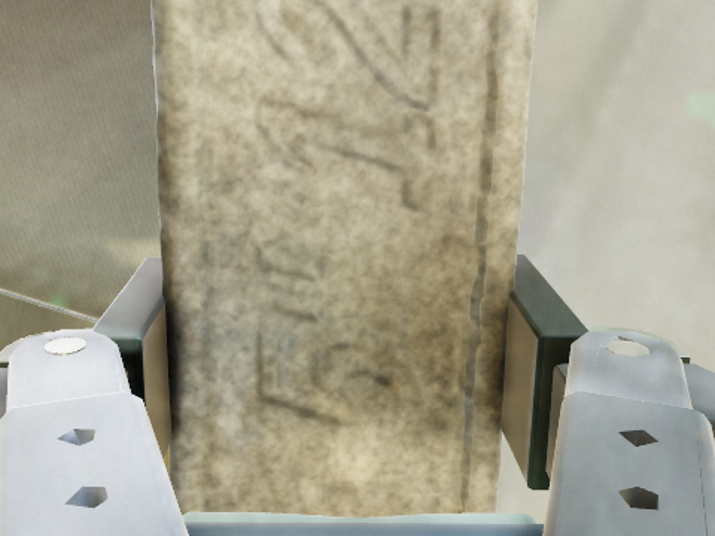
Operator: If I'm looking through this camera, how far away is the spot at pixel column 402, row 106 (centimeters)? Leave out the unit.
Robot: 10.9
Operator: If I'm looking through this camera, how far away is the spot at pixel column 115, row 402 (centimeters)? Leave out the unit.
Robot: 6.8
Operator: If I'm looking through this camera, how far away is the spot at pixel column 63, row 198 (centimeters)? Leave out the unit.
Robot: 28.0
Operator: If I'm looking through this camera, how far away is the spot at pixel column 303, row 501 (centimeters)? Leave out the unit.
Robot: 12.3
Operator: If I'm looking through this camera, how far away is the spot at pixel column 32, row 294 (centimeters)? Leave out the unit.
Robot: 29.5
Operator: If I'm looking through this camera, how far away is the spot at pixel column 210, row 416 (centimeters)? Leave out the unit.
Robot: 11.7
